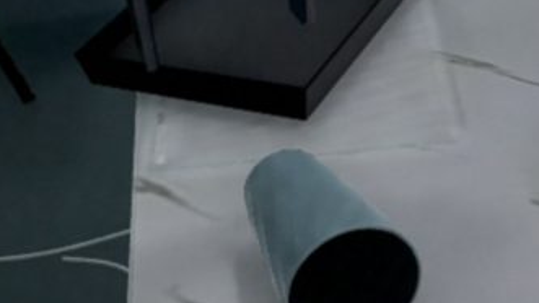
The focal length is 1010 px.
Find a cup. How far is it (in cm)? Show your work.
Location: (334, 263)
Endpoints: (276, 293), (368, 202)
Size in pixels = sqrt((368 - 276)^2 + (293 - 202)^2) = 129 px
Actual size: about 7.7 cm
Depth = focal length * actual size / size in pixels = 1010 * 7.7 / 129 = 60.3 cm
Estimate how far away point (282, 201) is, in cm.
61.7
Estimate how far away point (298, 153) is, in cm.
67.0
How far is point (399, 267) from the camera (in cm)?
61.2
